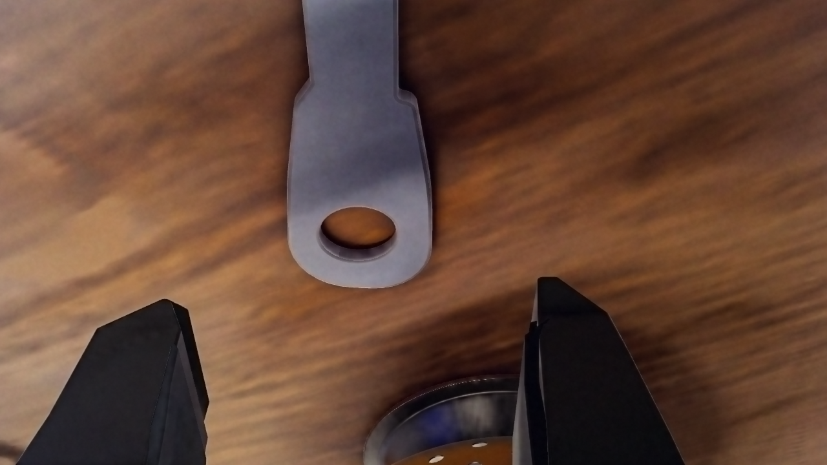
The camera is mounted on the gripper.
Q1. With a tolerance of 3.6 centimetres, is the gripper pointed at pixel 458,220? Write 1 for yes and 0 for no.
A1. 1

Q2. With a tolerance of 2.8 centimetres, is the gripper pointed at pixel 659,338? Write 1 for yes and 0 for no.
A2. 0

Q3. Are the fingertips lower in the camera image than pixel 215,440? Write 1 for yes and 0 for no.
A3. 0.

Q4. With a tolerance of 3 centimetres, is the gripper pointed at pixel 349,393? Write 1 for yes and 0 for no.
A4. 0

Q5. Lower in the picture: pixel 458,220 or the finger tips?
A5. The finger tips are lower in the picture.

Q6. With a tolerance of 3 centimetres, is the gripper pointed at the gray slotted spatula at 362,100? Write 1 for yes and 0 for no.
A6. 1

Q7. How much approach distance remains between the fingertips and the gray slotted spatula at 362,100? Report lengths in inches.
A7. Along the tool axis, the gray slotted spatula at 362,100 sits beyond the tool tip by 1.3 inches.

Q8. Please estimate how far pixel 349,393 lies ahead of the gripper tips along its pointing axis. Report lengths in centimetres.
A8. Moving straight along its axis, the tool tip reaches the level of pixel 349,393 after 3.8 centimetres.

